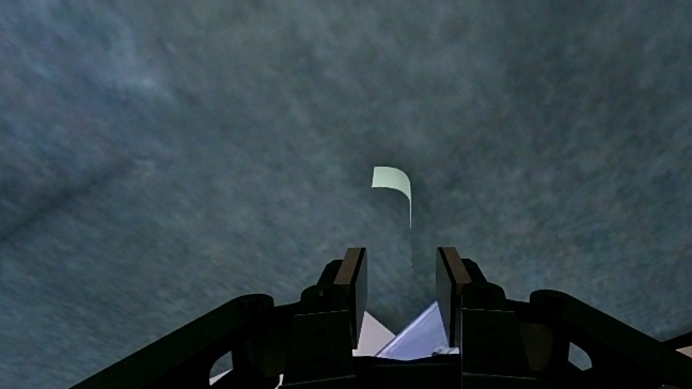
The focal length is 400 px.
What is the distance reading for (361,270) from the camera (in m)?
0.14

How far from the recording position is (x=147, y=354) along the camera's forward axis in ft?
0.29

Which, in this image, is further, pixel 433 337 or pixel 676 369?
pixel 433 337

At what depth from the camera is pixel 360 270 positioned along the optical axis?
132 mm

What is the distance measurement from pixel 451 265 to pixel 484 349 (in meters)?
0.06

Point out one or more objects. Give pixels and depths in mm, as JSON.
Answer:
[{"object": "light teal strip", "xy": [393, 175], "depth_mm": 174}]

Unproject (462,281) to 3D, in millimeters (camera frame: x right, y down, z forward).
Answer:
(36, 28, 115)

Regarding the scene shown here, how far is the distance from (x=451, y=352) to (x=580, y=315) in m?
0.14

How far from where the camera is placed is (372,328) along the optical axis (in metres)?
0.23

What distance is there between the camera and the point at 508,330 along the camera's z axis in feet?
0.25

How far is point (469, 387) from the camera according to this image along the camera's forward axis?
0.188ft

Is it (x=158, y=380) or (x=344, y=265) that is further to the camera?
(x=344, y=265)

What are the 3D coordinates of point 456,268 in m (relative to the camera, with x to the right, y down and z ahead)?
(0.037, 0.026, 0.125)

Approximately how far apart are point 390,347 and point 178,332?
117 millimetres

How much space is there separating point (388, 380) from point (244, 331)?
0.133 ft

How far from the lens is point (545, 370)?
0.10m

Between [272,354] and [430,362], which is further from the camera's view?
[272,354]

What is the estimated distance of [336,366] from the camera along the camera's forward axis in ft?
0.23
